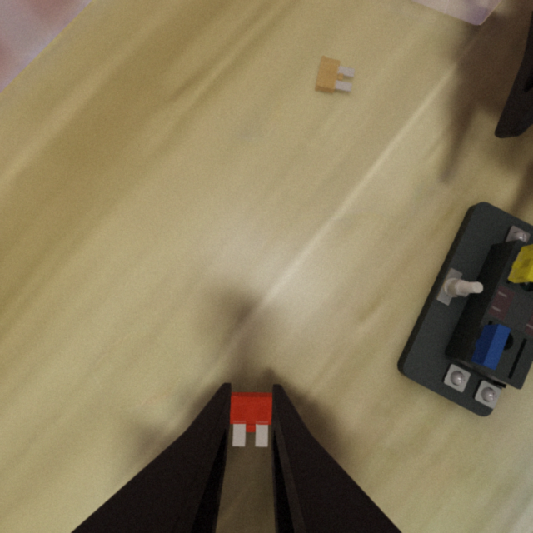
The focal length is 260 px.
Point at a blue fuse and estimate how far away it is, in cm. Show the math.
Position in the image: (495, 336)
Edges: (482, 365), (497, 324)
Span in the image = √((497 - 482)² + (365 - 324)²) = 44 px
True span ≈ 1.8 cm
Distance from the camera = focal length · true span / span in the image = 260 · 1.8 / 44 = 10.6 cm
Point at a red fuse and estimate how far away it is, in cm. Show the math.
Position in the image: (259, 409)
Edges: (230, 419), (271, 419)
Span in the image = 271 - 230 = 41 px
True span ≈ 1.6 cm
Distance from the camera = focal length · true span / span in the image = 260 · 1.6 / 41 = 10.1 cm
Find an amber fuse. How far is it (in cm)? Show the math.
Position in the image: (326, 77)
Edges: (332, 93), (338, 60)
Span in the image = √((338 - 332)² + (93 - 60)²) = 34 px
True span ≈ 1.8 cm
Distance from the camera = focal length · true span / span in the image = 260 · 1.8 / 34 = 13.8 cm
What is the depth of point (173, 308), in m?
0.132
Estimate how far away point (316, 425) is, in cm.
12.9
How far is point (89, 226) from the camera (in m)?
0.135
